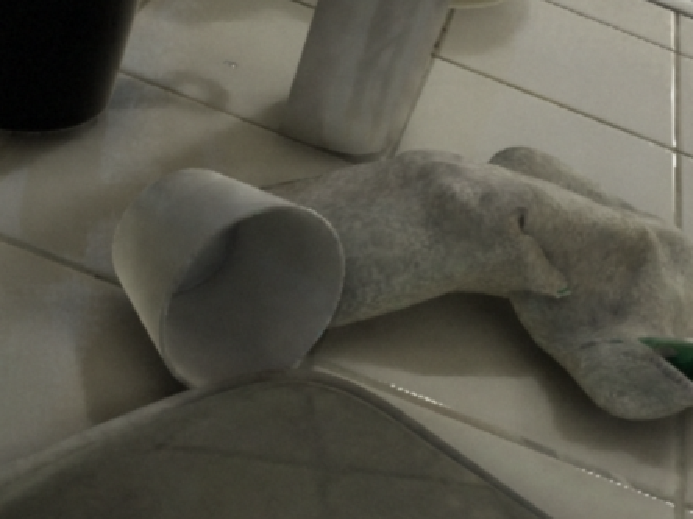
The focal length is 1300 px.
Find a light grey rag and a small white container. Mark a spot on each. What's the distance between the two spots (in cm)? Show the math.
Light grey rag: pixel (422, 215), depth ≈ 37.4 cm
Small white container: pixel (252, 237), depth ≈ 36.3 cm
Offset in the image plane ≈ 4.8 cm
Depth offset = 37.4 - 36.3 = 1.1 cm
Distance = √(offset in the image plane² + depth offset²) = √(4.8² + 1.1²) = 4.9 cm
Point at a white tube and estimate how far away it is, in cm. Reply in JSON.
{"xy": [373, 72], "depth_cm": 44.0}
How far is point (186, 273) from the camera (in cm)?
36.3
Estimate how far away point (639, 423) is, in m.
0.389
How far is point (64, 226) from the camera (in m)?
0.376
